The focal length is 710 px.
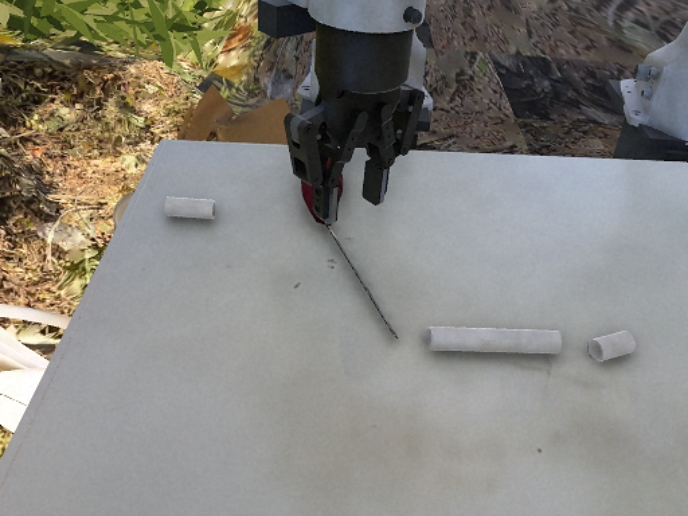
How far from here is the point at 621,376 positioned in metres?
0.582

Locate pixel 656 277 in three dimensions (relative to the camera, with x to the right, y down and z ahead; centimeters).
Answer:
(30.7, 1.9, 70.0)

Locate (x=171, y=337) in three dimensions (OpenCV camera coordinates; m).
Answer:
(-0.141, 0.065, 0.582)

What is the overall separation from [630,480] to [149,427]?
0.341m

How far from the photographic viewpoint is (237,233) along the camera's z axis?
0.710 metres

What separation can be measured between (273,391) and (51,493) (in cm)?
16.6

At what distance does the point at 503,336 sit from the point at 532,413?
69mm

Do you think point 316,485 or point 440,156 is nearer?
point 316,485

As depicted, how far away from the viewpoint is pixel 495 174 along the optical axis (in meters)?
0.849

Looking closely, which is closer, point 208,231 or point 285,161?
point 208,231

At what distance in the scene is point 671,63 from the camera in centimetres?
92.9

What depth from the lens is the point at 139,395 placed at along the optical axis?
20.83 inches

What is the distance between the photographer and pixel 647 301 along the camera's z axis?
66.7 centimetres

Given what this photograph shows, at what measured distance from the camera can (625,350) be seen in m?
0.592

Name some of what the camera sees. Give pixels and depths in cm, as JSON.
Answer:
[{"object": "long white pipe", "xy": [550, 341], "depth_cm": 58.5}, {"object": "short white pipe segment", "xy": [616, 348], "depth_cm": 58.8}, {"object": "cloth-wrapped hacksaw blade", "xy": [309, 191], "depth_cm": 74.3}]

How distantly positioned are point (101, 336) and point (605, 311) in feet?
1.451

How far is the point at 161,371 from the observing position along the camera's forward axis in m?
0.551

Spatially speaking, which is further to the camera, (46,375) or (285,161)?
(285,161)
